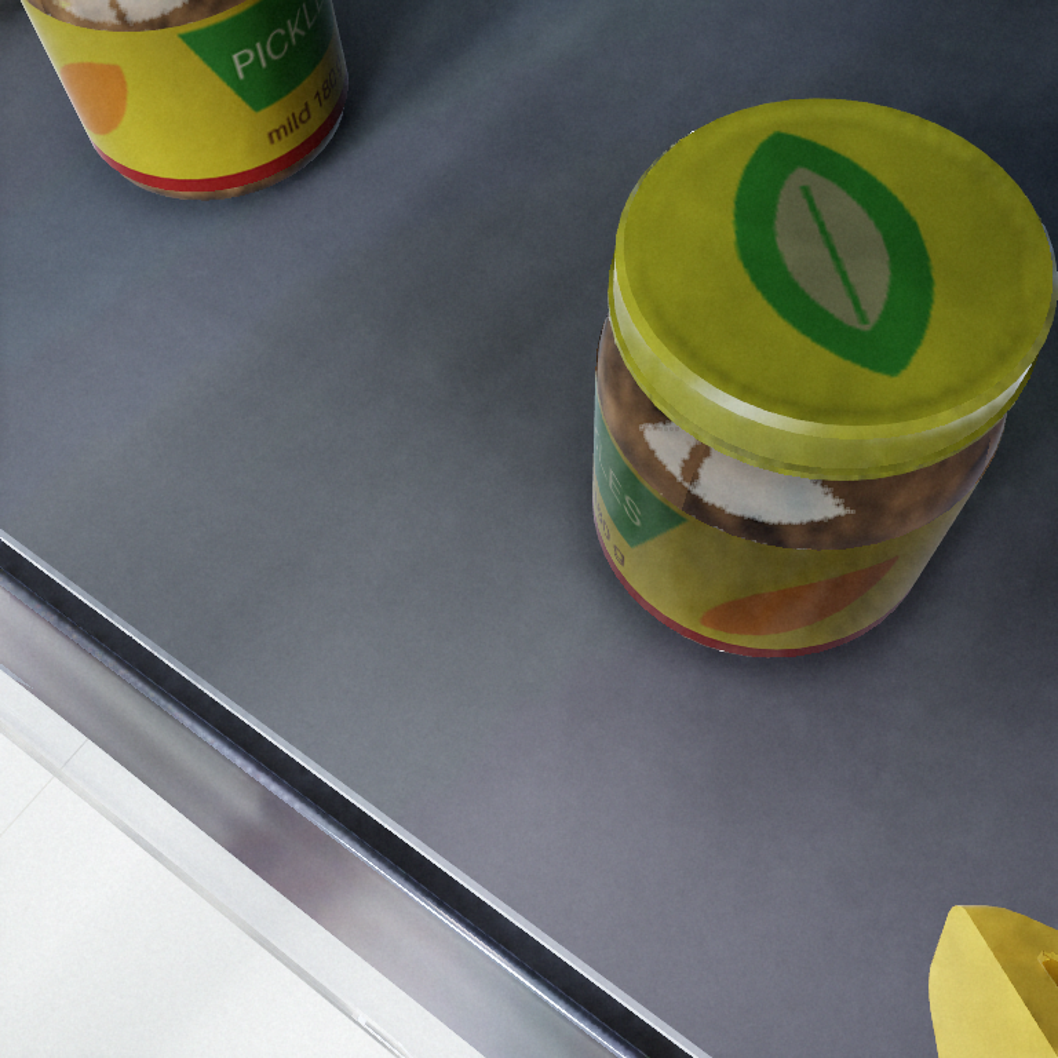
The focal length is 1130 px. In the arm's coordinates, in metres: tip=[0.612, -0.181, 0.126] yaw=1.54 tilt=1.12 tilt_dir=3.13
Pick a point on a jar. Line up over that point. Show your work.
Jar: pixel (732, 469)
Spot straight below the gripper: (505, 1017)
Error right in the image ≈ 0.036 m
Error up in the image ≈ 0.068 m
Image right, in the arm's axes = (cos(yaw), sin(yaw)) = (cos(1.54), sin(1.54)) = (0.031, 1.000)
Image up, in the arm's axes = (-sin(yaw), cos(yaw)) = (-1.000, 0.031)
Move = error right × image right + error up × image up = 0.036 × (0.031, 1.000) + 0.068 × (-1.000, 0.031) = (-0.067, 0.038) m
Target = tip + move = (0.612, -0.181) + (-0.067, 0.038) = (0.545, -0.143) m
Length of the move = √((-0.067)² + 0.038²) = 0.077 m
Lined up to begin with (within 0.02 m)? 0.077 ≥ 0.02, so no
